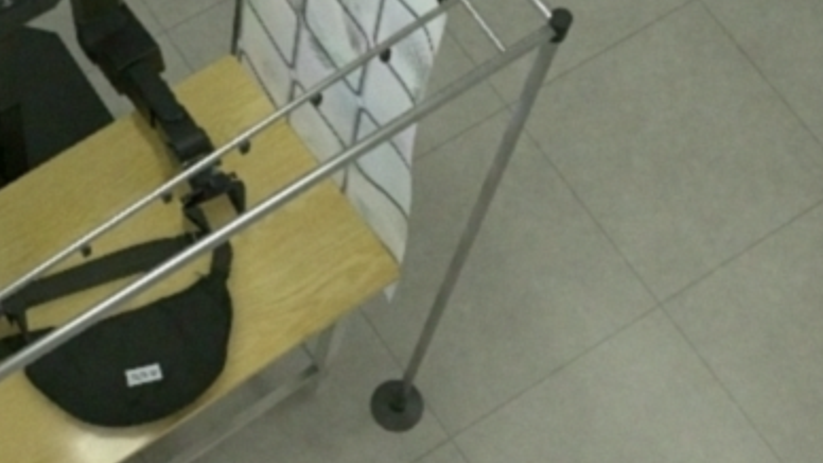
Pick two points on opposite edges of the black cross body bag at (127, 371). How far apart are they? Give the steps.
Physical size: about 34.8 cm
Opposite edges: (59, 405), (232, 319)
Apparent size = sqrt((232 - 59)^2 + (405 - 319)^2) = 193 px
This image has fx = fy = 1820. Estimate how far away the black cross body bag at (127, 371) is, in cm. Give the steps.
Distance from the camera = focal length * physical size / apparent size = 1820 * 34.8 / 193 = 328.2 cm
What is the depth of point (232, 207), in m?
3.404
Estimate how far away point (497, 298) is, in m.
4.170
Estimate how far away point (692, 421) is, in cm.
407.8
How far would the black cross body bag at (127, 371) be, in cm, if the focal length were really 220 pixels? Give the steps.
Distance from the camera = focal length * physical size / apparent size = 220 * 34.8 / 193 = 39.7 cm
